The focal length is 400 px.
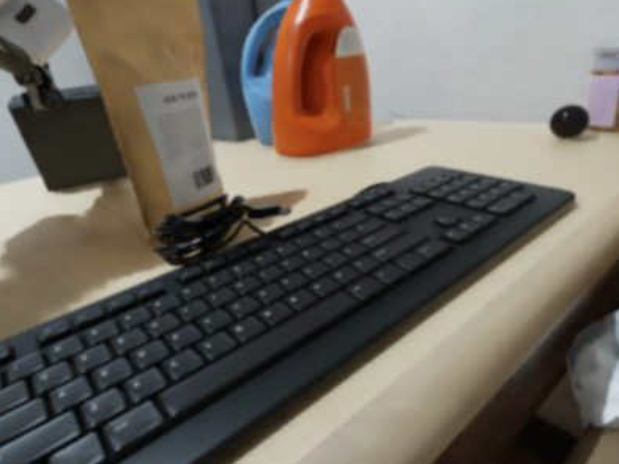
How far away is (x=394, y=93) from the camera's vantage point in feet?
3.070

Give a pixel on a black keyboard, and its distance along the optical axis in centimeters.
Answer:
[52, 444], 15.7 centimeters

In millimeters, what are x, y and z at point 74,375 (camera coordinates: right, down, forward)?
(-116, 71, 194)

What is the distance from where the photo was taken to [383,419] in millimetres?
172

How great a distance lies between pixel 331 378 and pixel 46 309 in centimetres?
22.8

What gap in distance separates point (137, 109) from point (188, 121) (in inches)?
2.03

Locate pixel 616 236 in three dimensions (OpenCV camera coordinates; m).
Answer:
(0.230, 0.004, 0.310)

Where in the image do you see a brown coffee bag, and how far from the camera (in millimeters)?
(167, 106), 360 millimeters

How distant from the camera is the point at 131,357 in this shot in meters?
0.200

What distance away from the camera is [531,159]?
0.498 meters

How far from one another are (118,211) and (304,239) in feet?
1.024

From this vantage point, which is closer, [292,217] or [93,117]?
[292,217]

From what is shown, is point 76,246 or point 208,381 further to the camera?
point 76,246

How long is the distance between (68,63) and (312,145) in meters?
1.914

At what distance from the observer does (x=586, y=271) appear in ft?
0.898

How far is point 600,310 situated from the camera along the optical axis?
40.0cm

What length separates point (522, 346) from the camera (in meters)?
0.219

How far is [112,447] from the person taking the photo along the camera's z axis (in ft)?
0.505

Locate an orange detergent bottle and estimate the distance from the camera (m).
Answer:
[323,77], 0.638 m
